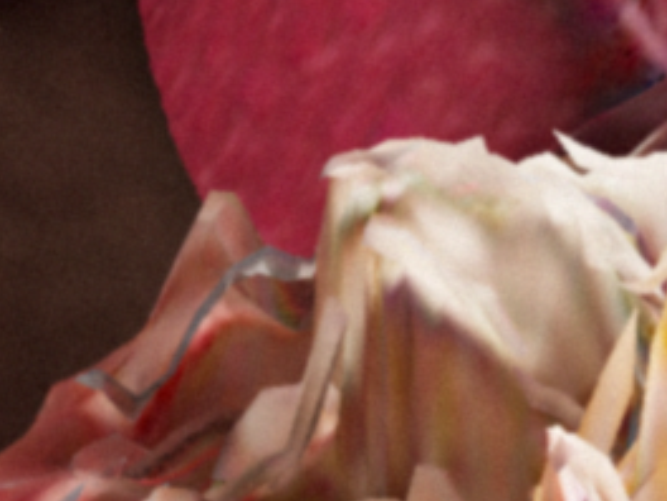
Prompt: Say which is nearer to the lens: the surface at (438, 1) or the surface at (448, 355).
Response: the surface at (448, 355)

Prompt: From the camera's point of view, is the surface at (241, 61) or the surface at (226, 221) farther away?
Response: the surface at (241, 61)

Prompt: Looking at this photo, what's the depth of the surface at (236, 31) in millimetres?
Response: 945 mm

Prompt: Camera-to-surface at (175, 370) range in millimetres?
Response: 481 mm

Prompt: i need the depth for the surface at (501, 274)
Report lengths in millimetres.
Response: 435 mm

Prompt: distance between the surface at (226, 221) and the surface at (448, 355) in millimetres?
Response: 55 mm

